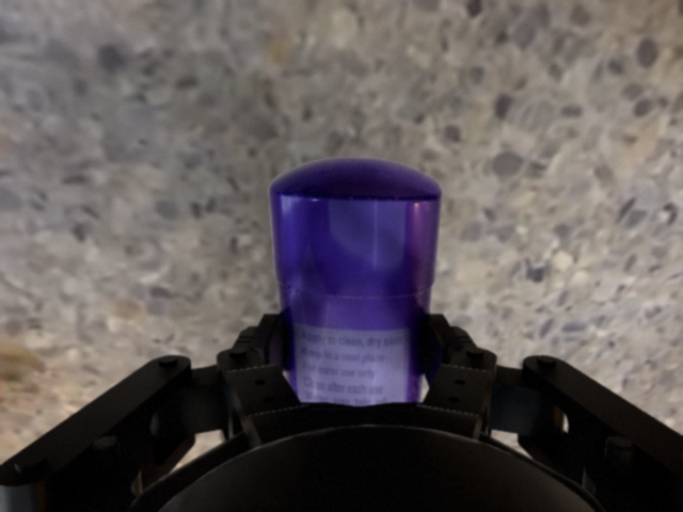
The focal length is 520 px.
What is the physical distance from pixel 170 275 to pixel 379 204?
0.119 metres

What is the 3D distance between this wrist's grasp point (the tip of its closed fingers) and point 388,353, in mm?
21

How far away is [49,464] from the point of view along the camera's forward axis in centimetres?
9.6

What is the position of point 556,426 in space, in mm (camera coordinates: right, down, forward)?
(58, 46, 139)

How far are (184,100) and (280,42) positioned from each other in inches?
1.67

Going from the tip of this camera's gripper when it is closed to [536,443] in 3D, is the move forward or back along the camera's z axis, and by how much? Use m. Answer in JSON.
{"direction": "back", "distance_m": 0.051}

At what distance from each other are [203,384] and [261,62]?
0.121 metres

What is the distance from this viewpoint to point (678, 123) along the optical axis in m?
0.237

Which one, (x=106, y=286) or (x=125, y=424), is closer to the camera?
(x=125, y=424)

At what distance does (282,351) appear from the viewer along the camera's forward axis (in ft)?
0.616

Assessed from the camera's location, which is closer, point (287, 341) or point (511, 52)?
point (287, 341)

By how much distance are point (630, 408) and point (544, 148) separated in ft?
0.468

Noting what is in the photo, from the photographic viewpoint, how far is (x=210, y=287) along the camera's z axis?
9.14 inches

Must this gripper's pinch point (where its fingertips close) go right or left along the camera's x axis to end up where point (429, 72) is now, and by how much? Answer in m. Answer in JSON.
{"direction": "right", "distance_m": 0.031}

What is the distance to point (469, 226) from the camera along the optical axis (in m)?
0.242

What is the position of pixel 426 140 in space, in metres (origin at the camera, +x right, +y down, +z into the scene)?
(0.036, -0.049, 0.220)

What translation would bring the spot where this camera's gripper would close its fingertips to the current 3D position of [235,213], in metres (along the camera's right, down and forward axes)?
(-0.049, -0.050, 0.029)

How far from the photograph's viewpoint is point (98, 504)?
97 millimetres

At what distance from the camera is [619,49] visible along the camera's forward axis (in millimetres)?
217

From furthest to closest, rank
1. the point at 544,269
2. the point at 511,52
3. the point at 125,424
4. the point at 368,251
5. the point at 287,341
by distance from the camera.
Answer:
the point at 544,269
the point at 511,52
the point at 287,341
the point at 368,251
the point at 125,424

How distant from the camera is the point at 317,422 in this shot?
0.096m

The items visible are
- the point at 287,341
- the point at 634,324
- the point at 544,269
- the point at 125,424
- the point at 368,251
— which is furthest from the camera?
the point at 634,324

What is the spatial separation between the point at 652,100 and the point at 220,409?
222 millimetres

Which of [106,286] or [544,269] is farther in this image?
[544,269]

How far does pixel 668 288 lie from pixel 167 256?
0.853ft

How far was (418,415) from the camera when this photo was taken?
3.90 inches

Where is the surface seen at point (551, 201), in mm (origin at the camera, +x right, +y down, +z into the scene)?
(99, -26, 244)
